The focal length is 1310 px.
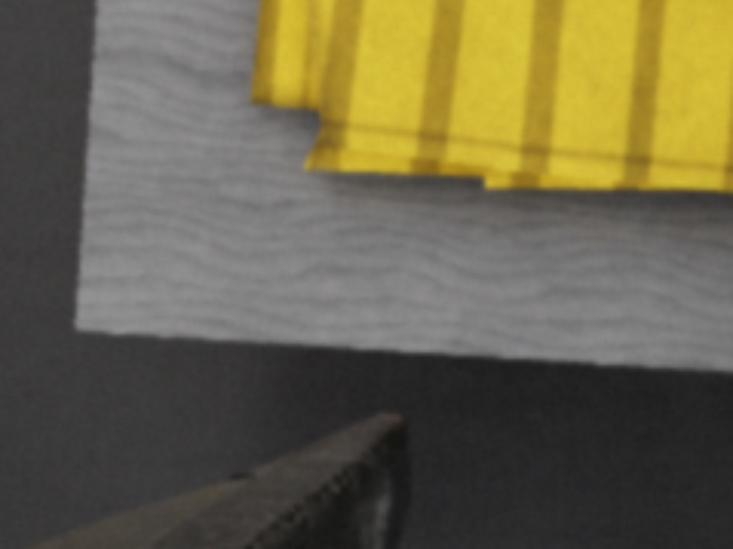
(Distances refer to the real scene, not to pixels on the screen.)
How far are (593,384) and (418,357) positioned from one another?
0.061 meters

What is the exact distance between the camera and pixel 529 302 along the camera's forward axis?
1.145ft

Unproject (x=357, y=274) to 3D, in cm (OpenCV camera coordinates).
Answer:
(-0.2, 0.0, 35.7)

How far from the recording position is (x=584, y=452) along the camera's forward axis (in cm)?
44.1

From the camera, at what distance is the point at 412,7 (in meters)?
0.346

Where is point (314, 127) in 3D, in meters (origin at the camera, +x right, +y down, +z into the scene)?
(-0.013, -0.039, 0.362)

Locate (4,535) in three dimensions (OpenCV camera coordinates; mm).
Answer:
(-122, 90, 471)

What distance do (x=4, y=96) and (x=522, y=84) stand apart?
216mm

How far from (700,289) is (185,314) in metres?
0.138

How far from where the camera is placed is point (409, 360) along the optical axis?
1.487 ft

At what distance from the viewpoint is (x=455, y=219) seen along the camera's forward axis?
13.93 inches

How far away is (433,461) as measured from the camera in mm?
449

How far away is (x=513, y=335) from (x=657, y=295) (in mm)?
40

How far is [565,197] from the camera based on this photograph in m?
0.350

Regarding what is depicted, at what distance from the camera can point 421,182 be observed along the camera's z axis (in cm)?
35.6

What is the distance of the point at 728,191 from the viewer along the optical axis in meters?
0.343

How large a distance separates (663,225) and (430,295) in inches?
2.56

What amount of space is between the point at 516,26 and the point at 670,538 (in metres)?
0.190
